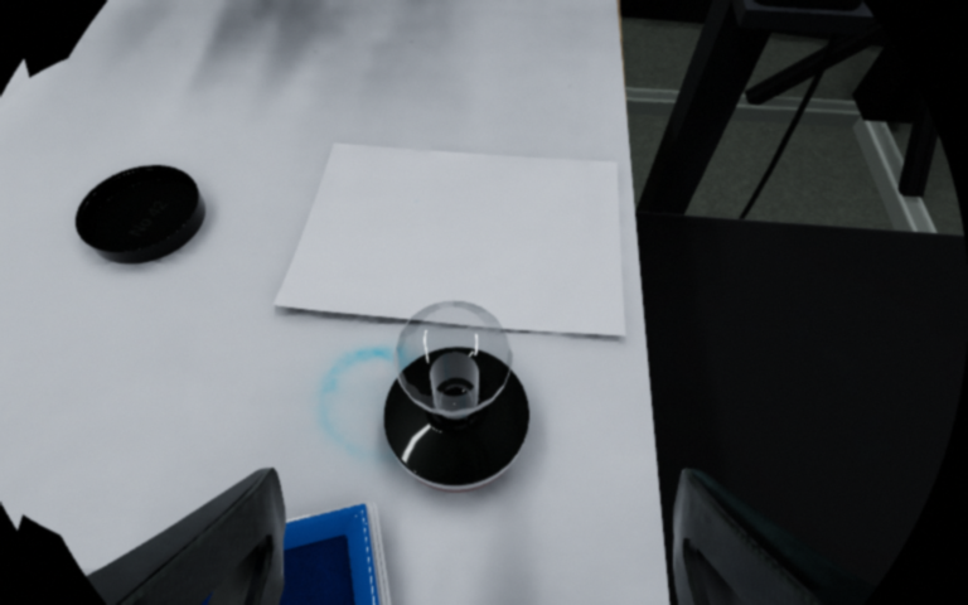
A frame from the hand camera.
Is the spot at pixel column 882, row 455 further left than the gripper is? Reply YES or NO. NO
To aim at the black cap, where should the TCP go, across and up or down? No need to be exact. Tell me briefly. About 16cm to the left and 1cm up.
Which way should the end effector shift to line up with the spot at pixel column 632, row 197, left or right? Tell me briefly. right
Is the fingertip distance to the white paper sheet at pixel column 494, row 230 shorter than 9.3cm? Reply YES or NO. NO
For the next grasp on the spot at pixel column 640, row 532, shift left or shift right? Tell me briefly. My answer: right.
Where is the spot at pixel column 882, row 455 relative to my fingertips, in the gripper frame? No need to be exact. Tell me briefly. Move 28cm to the right, 19cm down and 23cm forward.
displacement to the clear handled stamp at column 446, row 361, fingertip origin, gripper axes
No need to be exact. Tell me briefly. That's 1cm to the left, 0cm up and 5cm forward.
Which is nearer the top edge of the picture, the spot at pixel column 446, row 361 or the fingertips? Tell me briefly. The spot at pixel column 446, row 361 is nearer the top of the picture than the fingertips.
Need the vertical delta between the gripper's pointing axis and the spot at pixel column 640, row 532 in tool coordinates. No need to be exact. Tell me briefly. Move 7cm down.
